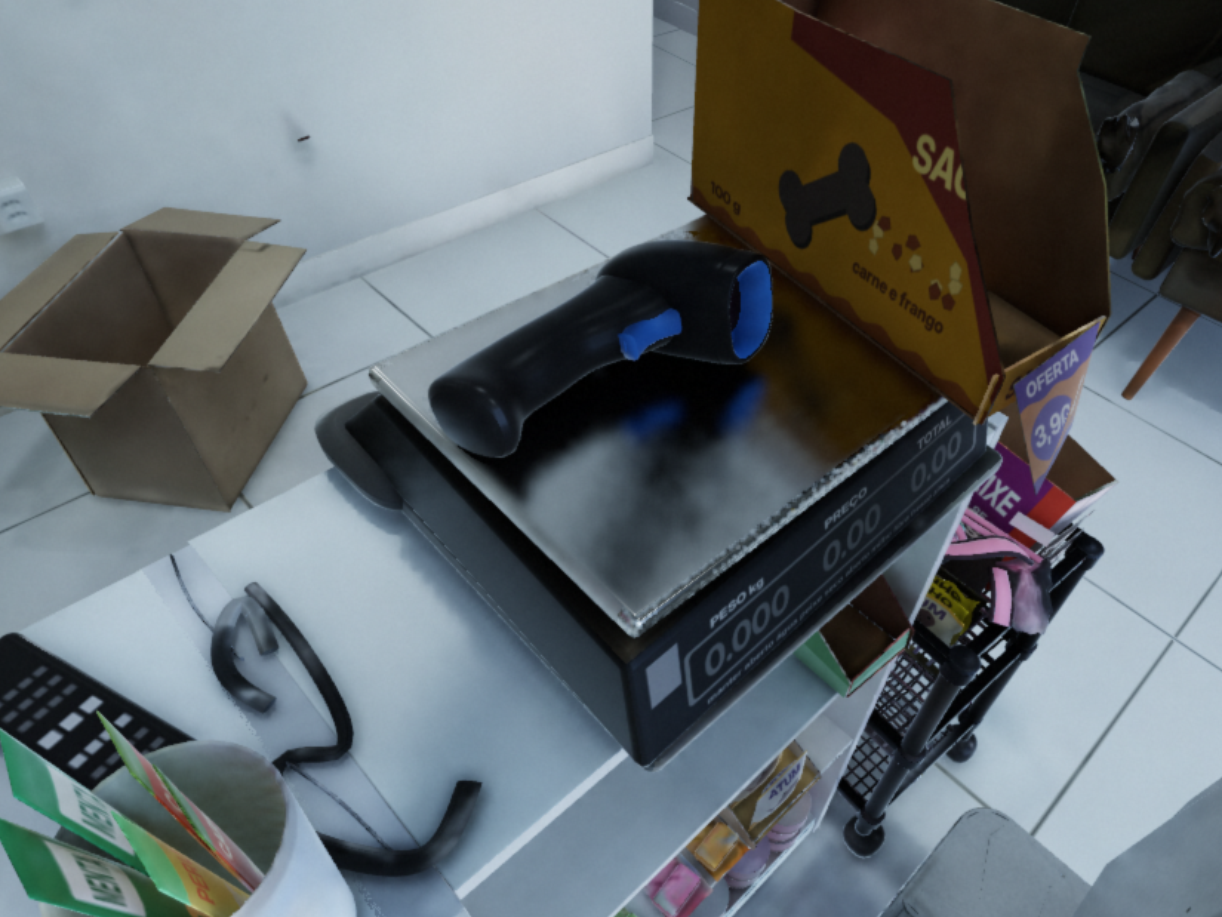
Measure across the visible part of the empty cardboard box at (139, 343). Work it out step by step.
True span ≈ 57.5 cm
Edge pixels: (123, 499), (154, 212)
Span in pixels = √((154 - 123)² + (499 - 212)²) = 289 px
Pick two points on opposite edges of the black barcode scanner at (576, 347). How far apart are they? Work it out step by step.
True span ≈ 18.8 cm
Edge pixels: (429, 405), (771, 271)
Span in pixels = √((771 - 429)² + (405 - 271)²) = 367 px
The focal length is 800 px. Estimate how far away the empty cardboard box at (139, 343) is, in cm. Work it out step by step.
Depth = focal length · true span / span in pixels = 800 · 57.5 / 289 = 159.2 cm
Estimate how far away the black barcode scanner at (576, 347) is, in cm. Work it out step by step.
Depth = focal length · true span / span in pixels = 800 · 18.8 / 367 = 41.0 cm
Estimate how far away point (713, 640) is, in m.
0.400
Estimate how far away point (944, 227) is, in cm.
40.0
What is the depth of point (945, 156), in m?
0.382
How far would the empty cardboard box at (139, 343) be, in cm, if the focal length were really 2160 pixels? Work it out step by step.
Depth = focal length · true span / span in pixels = 2160 · 57.5 / 289 = 429.8 cm
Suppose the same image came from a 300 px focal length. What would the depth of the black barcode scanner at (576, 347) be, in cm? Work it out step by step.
Depth = focal length · true span / span in pixels = 300 · 18.8 / 367 = 15.4 cm
